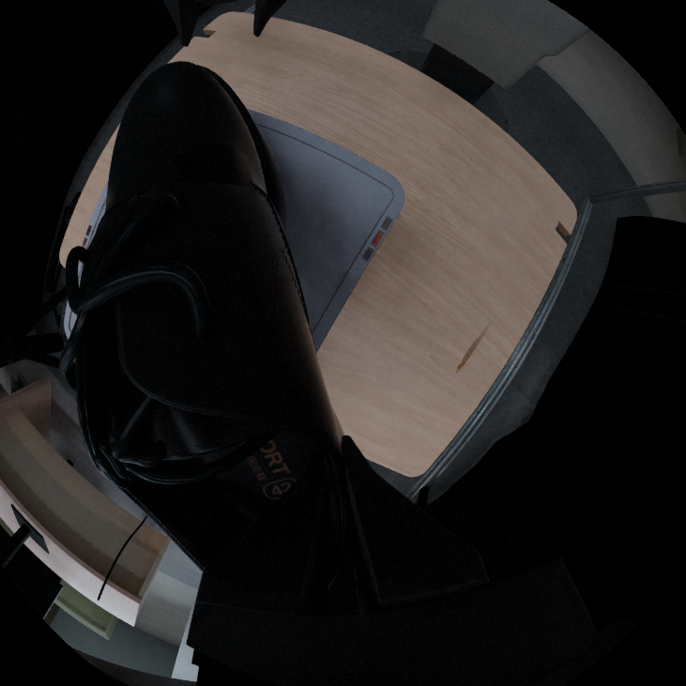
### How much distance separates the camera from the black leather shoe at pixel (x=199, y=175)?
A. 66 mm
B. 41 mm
A

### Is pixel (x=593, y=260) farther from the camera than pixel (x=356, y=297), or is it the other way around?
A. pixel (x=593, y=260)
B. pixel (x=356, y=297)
A

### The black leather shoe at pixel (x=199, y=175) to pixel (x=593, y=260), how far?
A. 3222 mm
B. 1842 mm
B

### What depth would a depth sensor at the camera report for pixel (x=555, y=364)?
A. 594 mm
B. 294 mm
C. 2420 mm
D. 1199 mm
D

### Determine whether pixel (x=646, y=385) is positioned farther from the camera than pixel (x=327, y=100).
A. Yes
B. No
A

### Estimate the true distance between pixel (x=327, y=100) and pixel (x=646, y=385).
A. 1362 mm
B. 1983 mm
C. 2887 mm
A

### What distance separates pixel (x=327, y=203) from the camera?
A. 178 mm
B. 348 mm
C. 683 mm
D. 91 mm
A

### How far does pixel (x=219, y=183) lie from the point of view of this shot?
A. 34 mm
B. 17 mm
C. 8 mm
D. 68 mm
D

